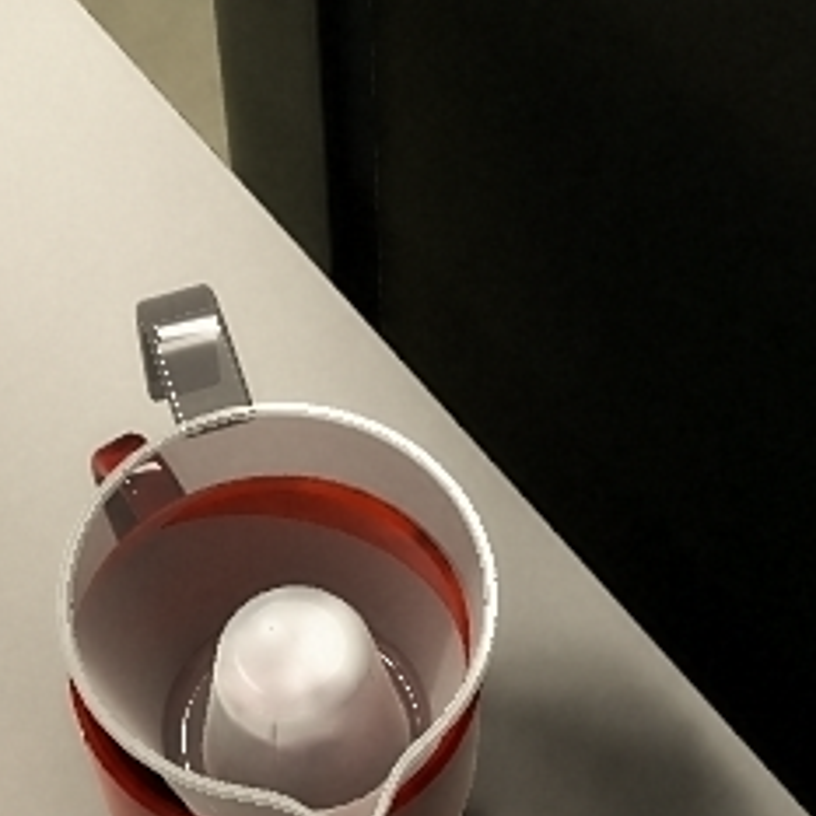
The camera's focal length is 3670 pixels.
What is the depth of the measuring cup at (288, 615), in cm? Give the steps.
Real size ≈ 8.7 cm
Opposite edges: (105, 477), (444, 734)
Size in pixels = √((444 - 105)² + (734 - 477)²) = 425 px
Distance from the camera = focal length × real size / size in pixels = 3670 × 8.7 / 425 = 75.1 cm
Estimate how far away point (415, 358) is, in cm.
104.1
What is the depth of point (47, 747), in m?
0.810
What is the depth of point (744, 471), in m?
0.886
